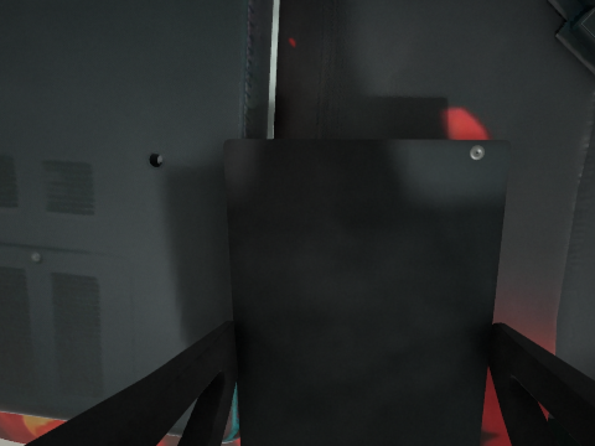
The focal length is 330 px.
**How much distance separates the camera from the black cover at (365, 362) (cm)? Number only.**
10.2

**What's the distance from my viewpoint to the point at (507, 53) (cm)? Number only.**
12.5

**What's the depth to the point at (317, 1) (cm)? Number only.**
13.5

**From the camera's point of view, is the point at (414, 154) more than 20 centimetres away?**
No.

